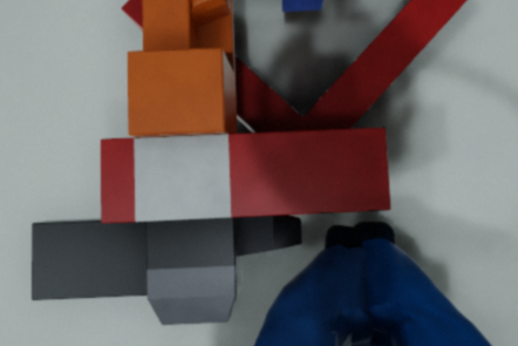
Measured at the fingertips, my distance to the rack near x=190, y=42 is six centimetres.
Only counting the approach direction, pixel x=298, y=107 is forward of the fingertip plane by four centimetres.
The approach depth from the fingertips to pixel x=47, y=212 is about two centimetres.
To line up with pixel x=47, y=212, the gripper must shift left.
